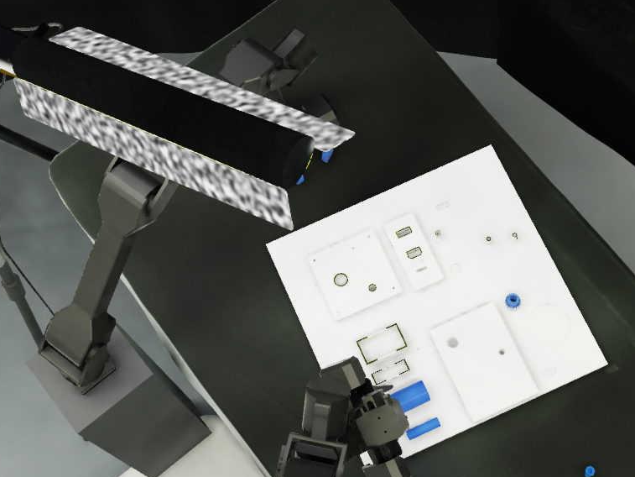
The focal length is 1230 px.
### I need to know: is the point at column 408, row 135 over 12 ft from the camera? Reply YES or NO.
NO

### What's the depth of the point at column 25, row 112 in this frame (feet)? Reply in plain English.
4.1 ft from the camera.

### From the camera, how far is the point at column 448, row 391 (feet)? Reply in plain English.
Roughly 5.9 ft from the viewpoint.

